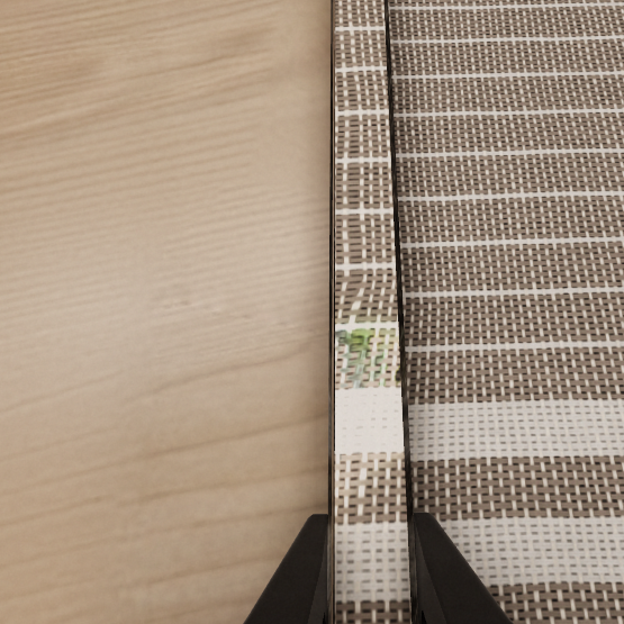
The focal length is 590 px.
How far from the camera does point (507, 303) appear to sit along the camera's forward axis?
0.421 ft

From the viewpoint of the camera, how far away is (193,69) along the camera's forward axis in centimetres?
16.8

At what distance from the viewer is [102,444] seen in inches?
5.15

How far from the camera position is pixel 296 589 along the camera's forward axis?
3.02 inches

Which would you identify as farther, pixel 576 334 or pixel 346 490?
pixel 576 334

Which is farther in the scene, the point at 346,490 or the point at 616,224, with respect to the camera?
the point at 616,224

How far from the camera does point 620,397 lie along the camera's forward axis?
0.389ft

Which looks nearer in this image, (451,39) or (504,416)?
(504,416)

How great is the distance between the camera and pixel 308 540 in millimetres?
91

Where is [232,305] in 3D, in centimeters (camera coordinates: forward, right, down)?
(14.0, -1.9, -0.2)

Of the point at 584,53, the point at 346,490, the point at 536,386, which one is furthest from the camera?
the point at 584,53

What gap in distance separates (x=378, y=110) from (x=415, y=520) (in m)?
0.086

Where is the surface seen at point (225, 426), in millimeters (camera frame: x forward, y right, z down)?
(130, -19, 25)

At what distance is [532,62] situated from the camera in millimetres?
153

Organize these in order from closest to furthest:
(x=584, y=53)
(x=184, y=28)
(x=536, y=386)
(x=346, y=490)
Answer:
(x=346, y=490) → (x=536, y=386) → (x=584, y=53) → (x=184, y=28)

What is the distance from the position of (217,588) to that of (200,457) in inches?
1.01

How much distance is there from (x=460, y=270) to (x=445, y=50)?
0.067m

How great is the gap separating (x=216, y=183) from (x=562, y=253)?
3.46 inches

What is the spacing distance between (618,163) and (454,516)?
0.308 feet

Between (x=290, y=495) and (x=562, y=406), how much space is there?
0.194 ft

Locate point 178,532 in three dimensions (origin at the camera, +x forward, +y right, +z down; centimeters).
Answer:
(12.3, -2.7, 4.5)

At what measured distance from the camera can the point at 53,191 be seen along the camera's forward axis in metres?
0.156

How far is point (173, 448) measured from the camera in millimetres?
129
